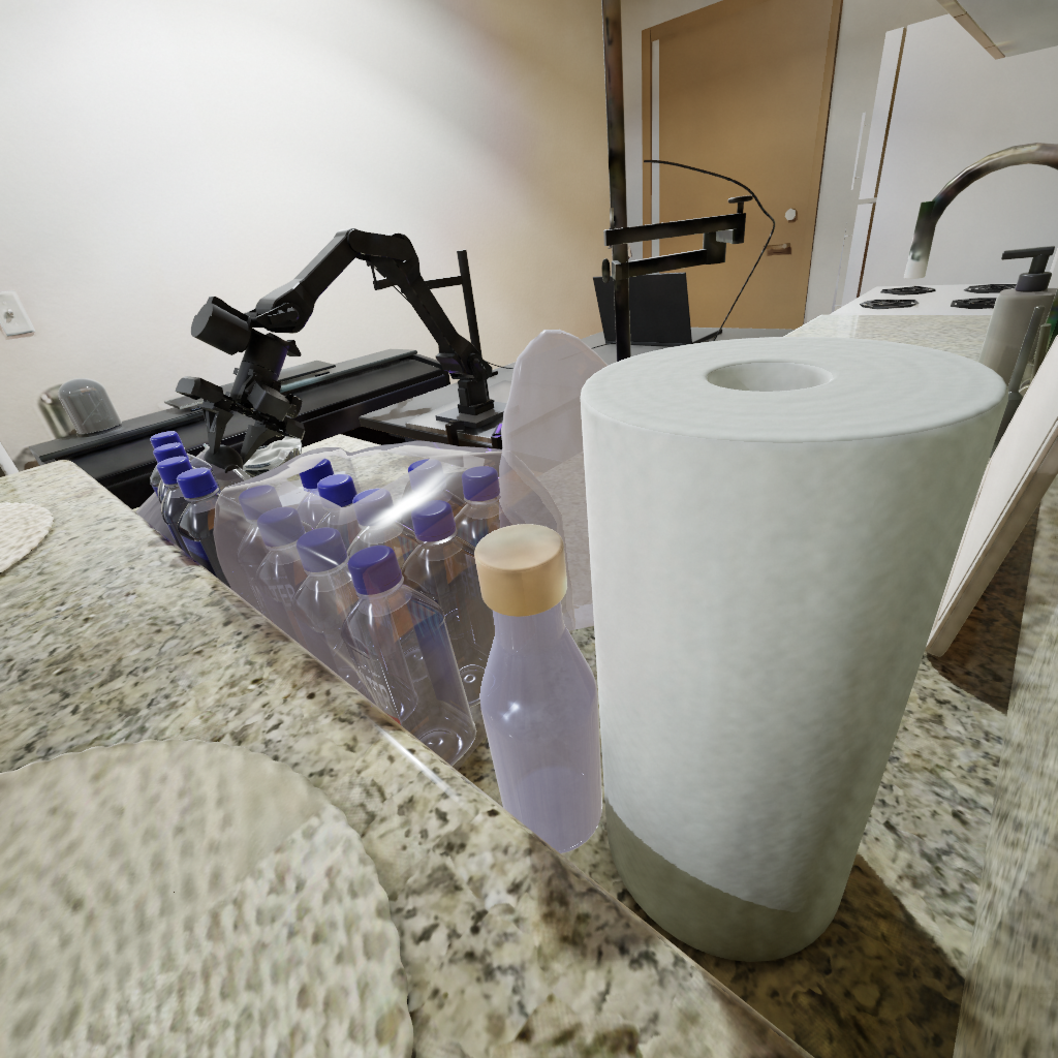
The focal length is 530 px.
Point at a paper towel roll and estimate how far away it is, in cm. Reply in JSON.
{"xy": [845, 454], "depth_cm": 14.3}
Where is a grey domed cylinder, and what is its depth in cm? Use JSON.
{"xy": [80, 399], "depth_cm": 162.8}
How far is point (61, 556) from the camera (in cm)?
54.2
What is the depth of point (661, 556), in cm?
18.3
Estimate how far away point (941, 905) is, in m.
0.297
